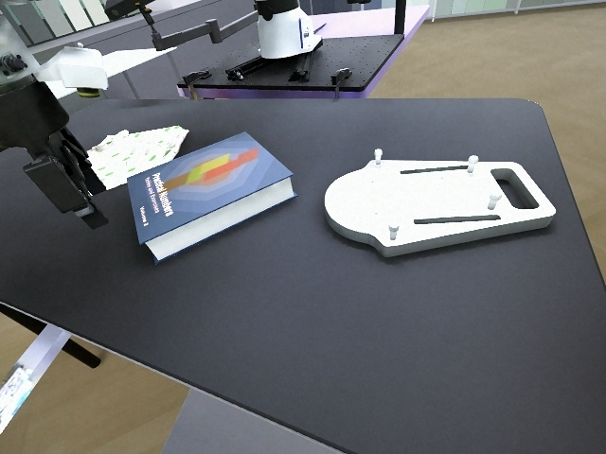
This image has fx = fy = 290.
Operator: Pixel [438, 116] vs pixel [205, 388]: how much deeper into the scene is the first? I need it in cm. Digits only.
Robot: 31.5
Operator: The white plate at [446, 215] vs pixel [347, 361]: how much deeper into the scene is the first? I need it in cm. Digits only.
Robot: 8.9
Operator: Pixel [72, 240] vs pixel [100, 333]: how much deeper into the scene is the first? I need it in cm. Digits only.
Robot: 13.9
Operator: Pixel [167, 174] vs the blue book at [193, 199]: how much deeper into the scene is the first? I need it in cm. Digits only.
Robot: 6.8
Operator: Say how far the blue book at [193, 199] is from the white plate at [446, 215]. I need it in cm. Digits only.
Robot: 35.5
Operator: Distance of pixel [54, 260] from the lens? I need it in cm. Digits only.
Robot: 46.0
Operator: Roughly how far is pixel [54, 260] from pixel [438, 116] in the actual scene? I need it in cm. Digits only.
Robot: 73.5
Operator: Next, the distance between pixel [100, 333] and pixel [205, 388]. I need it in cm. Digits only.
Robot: 16.2
